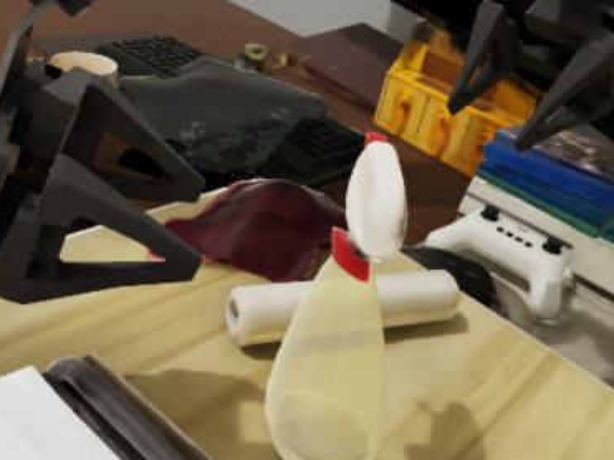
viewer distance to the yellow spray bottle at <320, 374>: 36 centimetres.
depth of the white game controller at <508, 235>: 71 centimetres.
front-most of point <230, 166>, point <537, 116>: Point <537, 116>.
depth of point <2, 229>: 28 centimetres.
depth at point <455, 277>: 63 centimetres.
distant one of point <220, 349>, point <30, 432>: Point <220, 349>.
